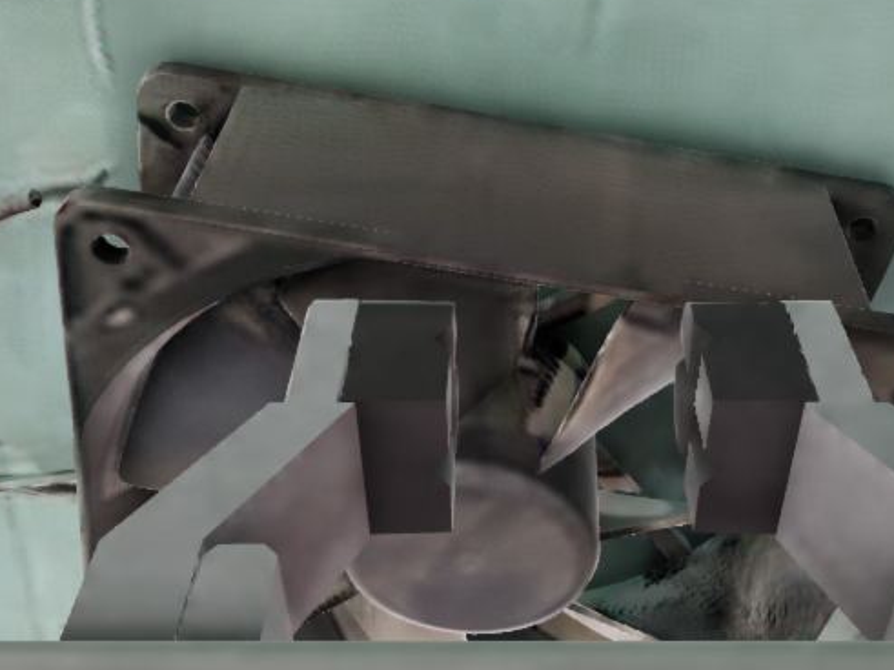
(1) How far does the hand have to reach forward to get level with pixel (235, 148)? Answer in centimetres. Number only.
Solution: 4
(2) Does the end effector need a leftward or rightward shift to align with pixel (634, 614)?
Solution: right
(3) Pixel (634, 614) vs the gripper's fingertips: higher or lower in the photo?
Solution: Lower
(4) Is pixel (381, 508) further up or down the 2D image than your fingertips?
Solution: Down
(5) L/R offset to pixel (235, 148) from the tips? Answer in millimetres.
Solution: 43 to the left
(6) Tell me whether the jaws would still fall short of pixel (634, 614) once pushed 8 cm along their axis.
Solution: Nope
